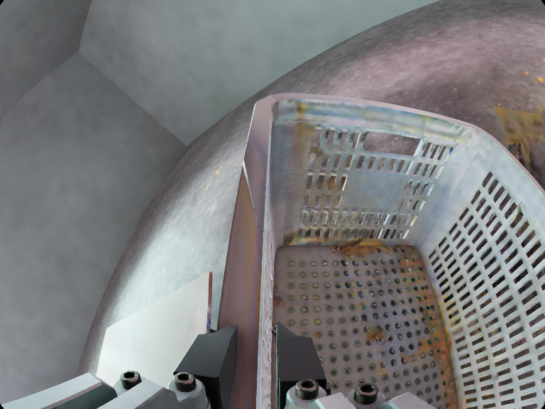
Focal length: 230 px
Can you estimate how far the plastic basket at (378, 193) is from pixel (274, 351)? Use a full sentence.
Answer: The direct distance between pixel (274, 351) and the plastic basket at (378, 193) works out to 29.0 centimetres.
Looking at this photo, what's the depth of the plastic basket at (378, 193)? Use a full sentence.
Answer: The estimated depth of the plastic basket at (378, 193) from the camera is 34.0 centimetres.
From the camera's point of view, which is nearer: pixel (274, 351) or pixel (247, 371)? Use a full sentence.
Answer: Of pixel (274, 351) and pixel (247, 371), nearest the camera position is pixel (247, 371).
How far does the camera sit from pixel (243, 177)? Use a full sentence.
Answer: The distance from the camera to pixel (243, 177) is 16.3 centimetres.
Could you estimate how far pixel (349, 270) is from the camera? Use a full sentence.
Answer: The estimated depth of pixel (349, 270) from the camera is 39.2 centimetres.
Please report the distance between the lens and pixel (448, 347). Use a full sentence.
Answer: The range from the camera to pixel (448, 347) is 27.0 centimetres.
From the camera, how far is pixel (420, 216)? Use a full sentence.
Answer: Along the camera's viewing axis, pixel (420, 216) is 37.4 centimetres out.
